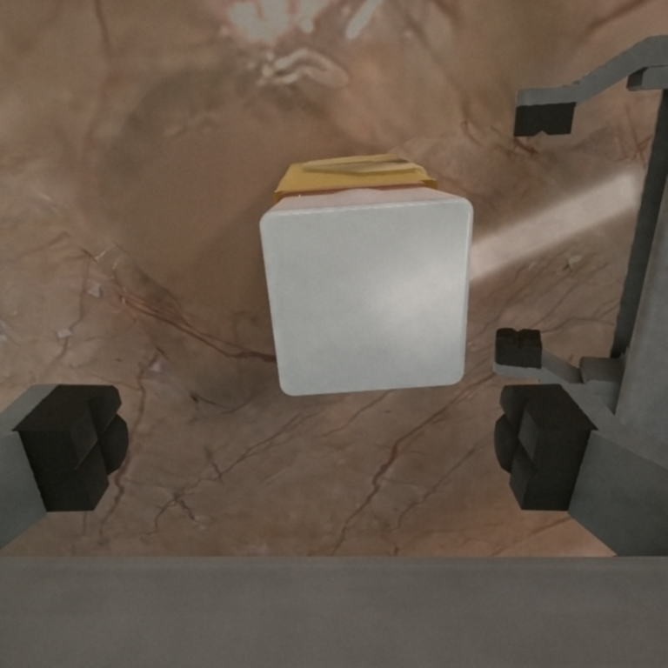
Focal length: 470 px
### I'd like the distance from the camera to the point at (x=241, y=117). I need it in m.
0.238 m

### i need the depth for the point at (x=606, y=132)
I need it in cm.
24.6 cm

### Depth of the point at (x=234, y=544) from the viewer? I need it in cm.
36.2 cm

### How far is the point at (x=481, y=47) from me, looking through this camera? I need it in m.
0.228 m

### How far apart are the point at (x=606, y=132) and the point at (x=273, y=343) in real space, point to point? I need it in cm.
21.7 cm

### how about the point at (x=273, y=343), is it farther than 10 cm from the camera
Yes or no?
yes

